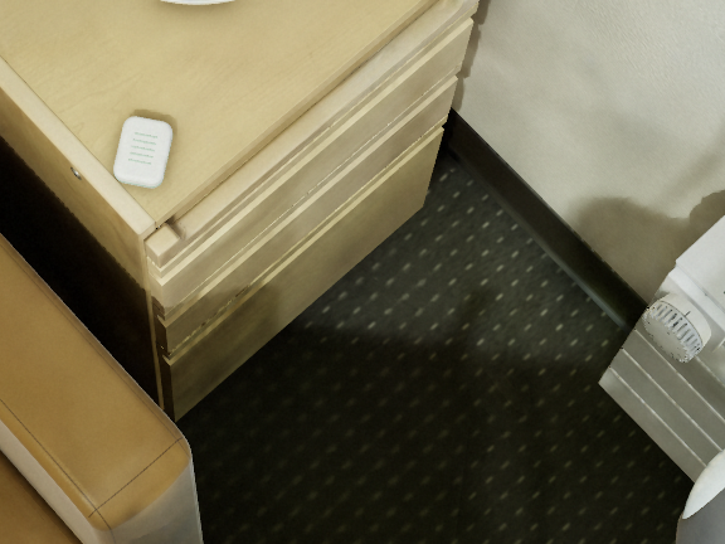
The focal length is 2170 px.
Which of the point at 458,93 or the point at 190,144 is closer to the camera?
the point at 190,144

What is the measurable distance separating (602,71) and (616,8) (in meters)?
0.129

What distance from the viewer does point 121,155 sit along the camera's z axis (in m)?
1.822

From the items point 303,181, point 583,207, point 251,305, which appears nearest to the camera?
point 303,181

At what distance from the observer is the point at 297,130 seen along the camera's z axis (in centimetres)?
189.4

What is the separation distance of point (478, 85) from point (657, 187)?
0.285m

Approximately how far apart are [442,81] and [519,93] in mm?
251

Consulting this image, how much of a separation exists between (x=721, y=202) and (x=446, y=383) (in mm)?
528

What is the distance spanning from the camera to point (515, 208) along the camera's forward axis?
2.582 meters

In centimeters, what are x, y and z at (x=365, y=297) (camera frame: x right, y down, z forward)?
(0.4, 3.0, 256.5)

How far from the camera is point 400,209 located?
8.003 ft

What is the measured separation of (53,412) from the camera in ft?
5.923

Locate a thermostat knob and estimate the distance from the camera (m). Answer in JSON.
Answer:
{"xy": [681, 343], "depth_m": 1.970}

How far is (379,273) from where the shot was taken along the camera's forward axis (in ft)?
8.446

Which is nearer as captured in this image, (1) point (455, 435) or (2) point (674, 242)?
(2) point (674, 242)

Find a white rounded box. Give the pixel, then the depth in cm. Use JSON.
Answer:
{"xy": [149, 168], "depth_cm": 182.0}

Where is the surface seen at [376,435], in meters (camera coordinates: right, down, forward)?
(0.017, 0.189, 2.517)

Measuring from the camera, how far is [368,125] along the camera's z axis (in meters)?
2.019

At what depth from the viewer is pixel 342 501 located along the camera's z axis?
249.2cm
